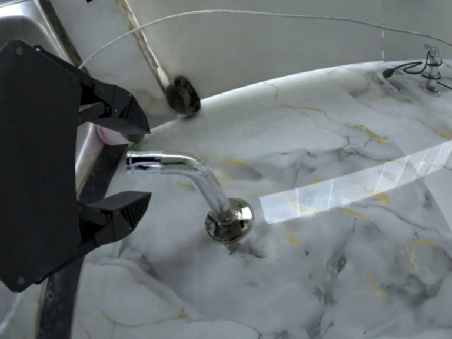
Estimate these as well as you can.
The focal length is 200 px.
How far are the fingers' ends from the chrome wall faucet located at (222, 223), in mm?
137
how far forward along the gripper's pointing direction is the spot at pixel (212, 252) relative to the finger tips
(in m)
0.073
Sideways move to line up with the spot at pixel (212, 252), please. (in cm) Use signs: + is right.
+5.7
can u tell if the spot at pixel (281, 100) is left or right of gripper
right
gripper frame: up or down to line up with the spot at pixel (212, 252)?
down
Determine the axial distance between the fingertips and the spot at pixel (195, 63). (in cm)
32.2
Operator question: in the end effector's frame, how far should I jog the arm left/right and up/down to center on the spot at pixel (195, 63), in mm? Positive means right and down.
-29, -272
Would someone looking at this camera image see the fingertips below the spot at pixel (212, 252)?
nope
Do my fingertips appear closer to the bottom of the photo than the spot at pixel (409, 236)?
nope
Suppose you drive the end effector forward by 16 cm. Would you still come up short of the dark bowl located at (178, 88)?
yep
